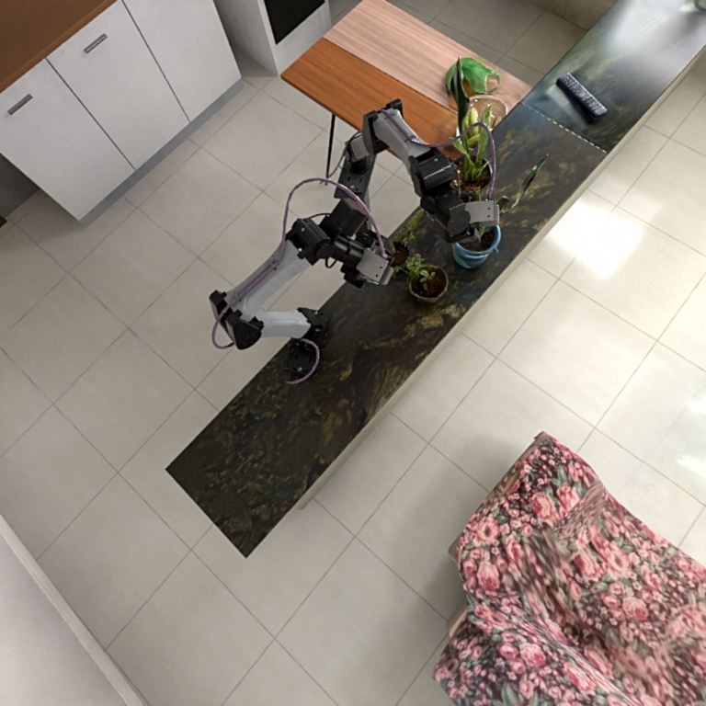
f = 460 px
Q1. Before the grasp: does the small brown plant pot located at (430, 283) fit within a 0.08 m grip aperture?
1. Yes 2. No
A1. 2

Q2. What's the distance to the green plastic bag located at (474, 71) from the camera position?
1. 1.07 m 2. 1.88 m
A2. 2

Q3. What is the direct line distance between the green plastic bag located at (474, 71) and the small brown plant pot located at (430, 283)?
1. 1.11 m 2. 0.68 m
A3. 1

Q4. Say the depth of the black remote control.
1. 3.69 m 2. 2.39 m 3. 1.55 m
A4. 3

